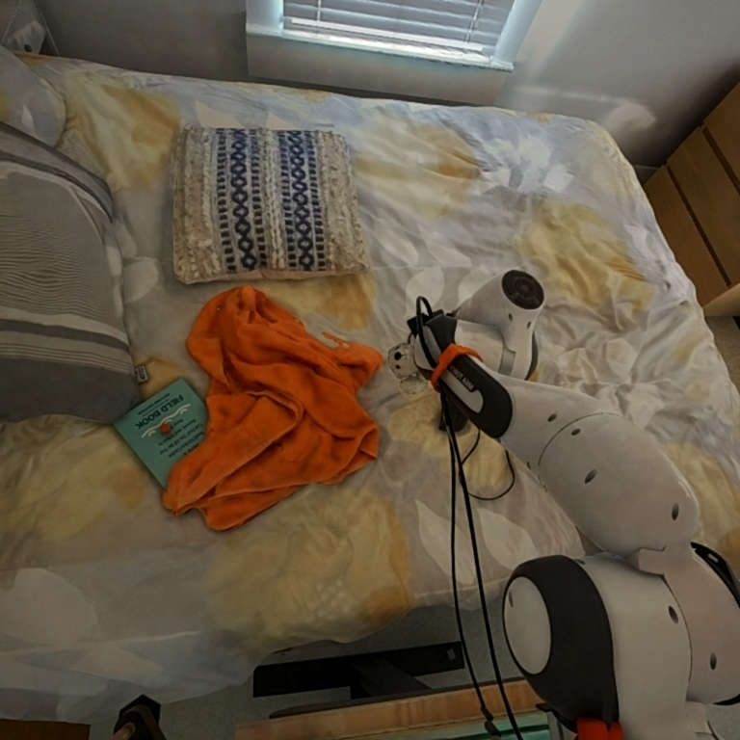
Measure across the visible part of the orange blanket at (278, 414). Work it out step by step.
Real size ≈ 37.0 cm
Edge pixels: (206, 404), (378, 429)
Size in the image = √((378 − 206)² + (429 − 404)²) = 174 px
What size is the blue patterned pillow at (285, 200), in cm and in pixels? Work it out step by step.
Real size ≈ 45.8 cm
Edge pixels: (173, 205), (356, 197)
Size in the image = √((356 − 173)² + (205 − 197)²) = 183 px
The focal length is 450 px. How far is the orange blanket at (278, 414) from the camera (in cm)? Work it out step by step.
Depth = focal length × real size ÷ size in the image = 450 × 37.0 ÷ 174 = 95.7 cm
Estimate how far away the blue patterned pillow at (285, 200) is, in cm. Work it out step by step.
Depth = focal length × real size ÷ size in the image = 450 × 45.8 ÷ 183 = 112.6 cm
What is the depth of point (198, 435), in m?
0.94
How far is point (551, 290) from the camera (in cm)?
130.2
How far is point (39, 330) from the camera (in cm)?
81.1
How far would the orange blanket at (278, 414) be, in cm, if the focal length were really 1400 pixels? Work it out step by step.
Depth = focal length × real size ÷ size in the image = 1400 × 37.0 ÷ 174 = 297.7 cm
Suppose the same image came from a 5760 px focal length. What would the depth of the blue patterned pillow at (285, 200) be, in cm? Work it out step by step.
Depth = focal length × real size ÷ size in the image = 5760 × 45.8 ÷ 183 = 1441.6 cm
